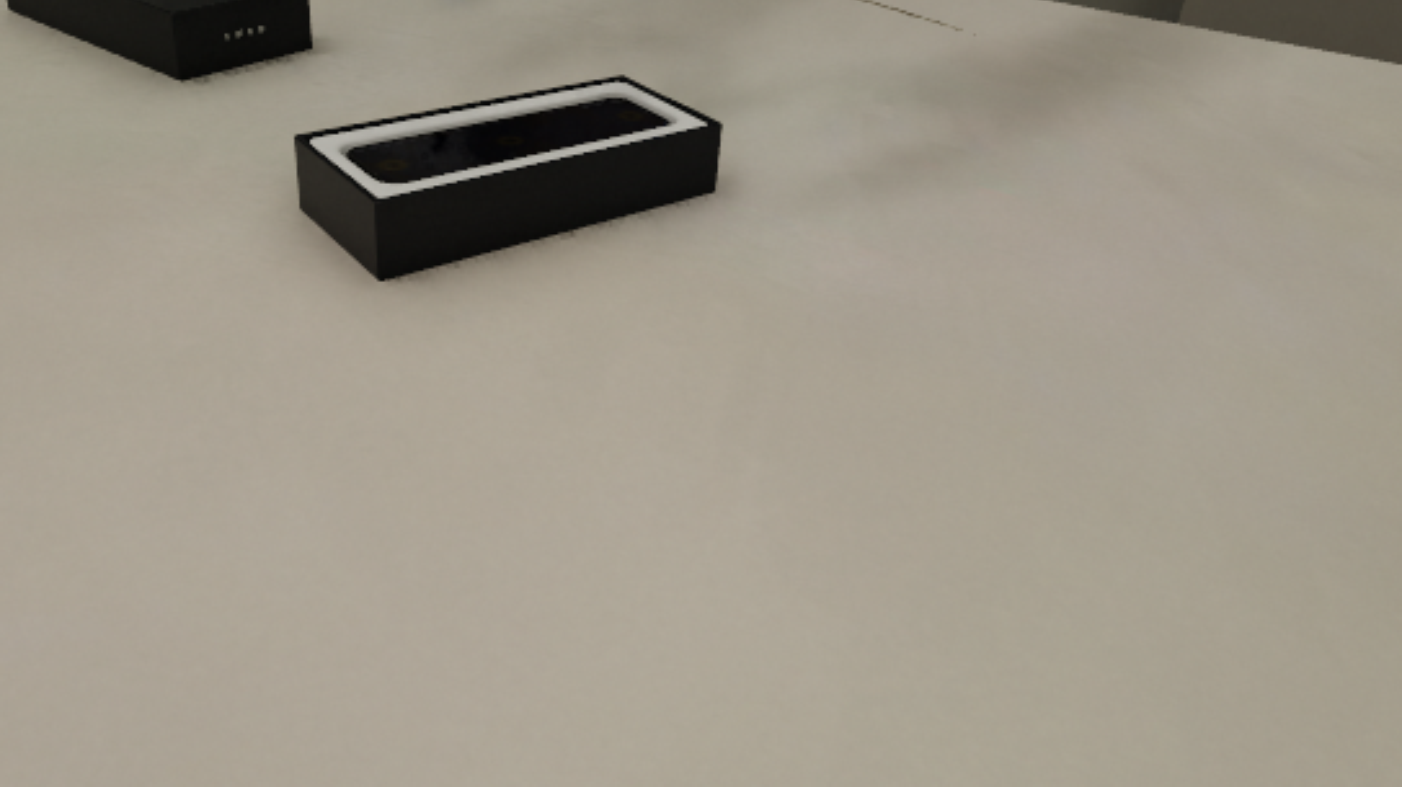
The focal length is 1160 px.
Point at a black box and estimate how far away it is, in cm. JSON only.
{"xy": [440, 228], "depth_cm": 27.3}
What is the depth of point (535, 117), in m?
0.319
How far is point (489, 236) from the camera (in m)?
0.283
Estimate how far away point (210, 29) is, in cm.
38.1
